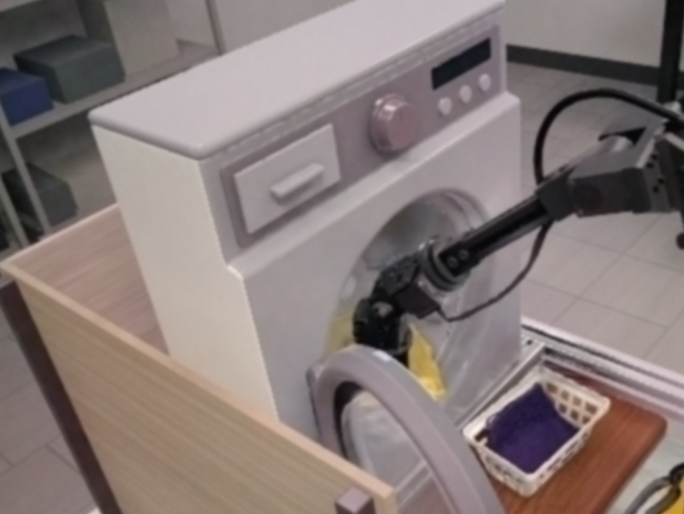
Looking through the camera, the washing machine soap drawer at (282,172) is about 0.605 metres away.
Between the white basket at (555,379) and the washing machine dial at (391,130), the more distant from the lens is the white basket.
From the washing machine soap drawer at (282,172) to the white basket at (555,379) it is 0.477 metres.
The nearer to the camera, of the spot at pixel (198,212) and the spot at pixel (109,492), is the spot at pixel (198,212).
The estimated depth of the spot at pixel (270,231) from the camera is 0.619 metres.
Along the camera's viewing axis, the spot at pixel (303,150) is 0.614 metres out.
The spot at pixel (647,425) lies at roughly 0.907 metres from the camera.
In camera coordinates, the spot at pixel (466,387) has a depth of 0.895 metres.
